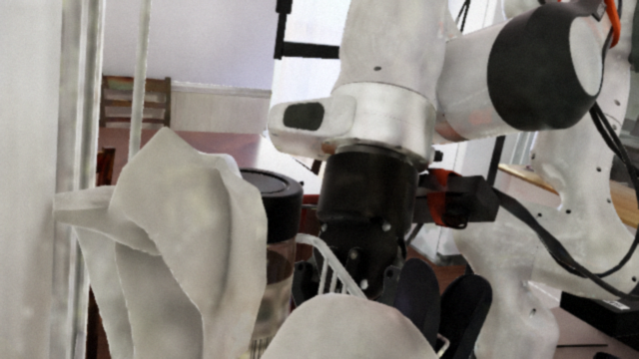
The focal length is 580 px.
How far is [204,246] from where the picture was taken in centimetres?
15.9

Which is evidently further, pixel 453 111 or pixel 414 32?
pixel 453 111

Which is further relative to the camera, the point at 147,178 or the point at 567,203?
the point at 567,203

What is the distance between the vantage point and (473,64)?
1.539 ft

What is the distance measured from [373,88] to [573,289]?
506mm

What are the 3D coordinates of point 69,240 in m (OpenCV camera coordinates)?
(-0.112, 0.028, 0.259)

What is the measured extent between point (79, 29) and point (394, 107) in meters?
0.248

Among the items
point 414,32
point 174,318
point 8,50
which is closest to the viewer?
point 8,50

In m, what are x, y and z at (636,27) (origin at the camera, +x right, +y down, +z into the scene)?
(0.399, -0.192, 0.728)

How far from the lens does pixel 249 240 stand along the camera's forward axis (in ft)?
0.491

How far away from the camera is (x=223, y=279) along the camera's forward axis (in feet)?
0.535

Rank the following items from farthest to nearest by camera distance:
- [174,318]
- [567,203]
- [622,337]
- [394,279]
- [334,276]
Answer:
[622,337]
[567,203]
[394,279]
[334,276]
[174,318]

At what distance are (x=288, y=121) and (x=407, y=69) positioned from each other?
0.329ft

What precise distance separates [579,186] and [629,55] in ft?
0.608

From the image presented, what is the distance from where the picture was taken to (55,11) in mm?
171

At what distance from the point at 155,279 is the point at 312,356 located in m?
0.100

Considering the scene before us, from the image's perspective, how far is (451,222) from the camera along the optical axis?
0.482 metres

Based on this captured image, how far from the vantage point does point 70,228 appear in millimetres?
258

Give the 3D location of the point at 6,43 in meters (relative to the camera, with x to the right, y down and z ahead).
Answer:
(-0.054, -0.023, 0.099)

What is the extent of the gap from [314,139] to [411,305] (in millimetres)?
267

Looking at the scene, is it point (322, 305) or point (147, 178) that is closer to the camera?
point (322, 305)

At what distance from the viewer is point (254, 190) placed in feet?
0.468

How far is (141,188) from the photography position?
0.156 m
